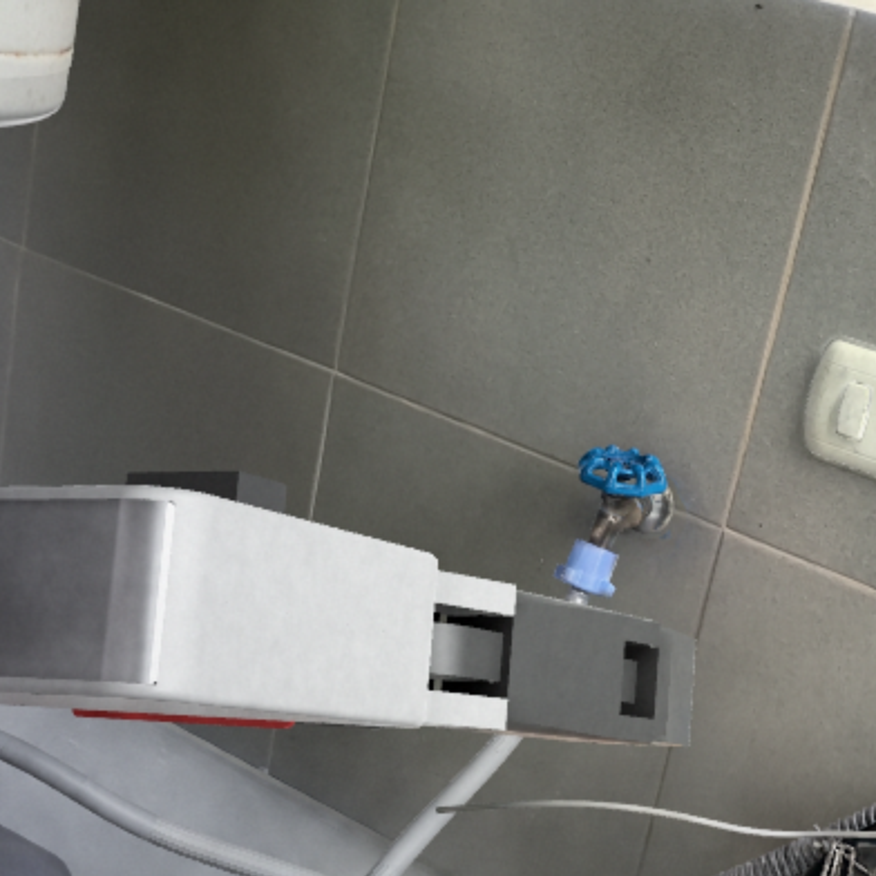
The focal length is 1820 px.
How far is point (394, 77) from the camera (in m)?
1.306
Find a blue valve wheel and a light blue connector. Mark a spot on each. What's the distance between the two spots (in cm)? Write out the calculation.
Blue valve wheel: at (591, 463), depth: about 117.9 cm
Light blue connector: at (586, 559), depth: about 119.1 cm
Difference across the image: about 6.3 cm
Depth difference = 119.1 - 117.9 = 1.2 cm
Distance = sqrt(difference across the image^2 + depth difference^2) = sqrt(6.3^2 + 1.2^2) = 6.4 cm
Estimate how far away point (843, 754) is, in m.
1.210
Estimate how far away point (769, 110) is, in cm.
115.9
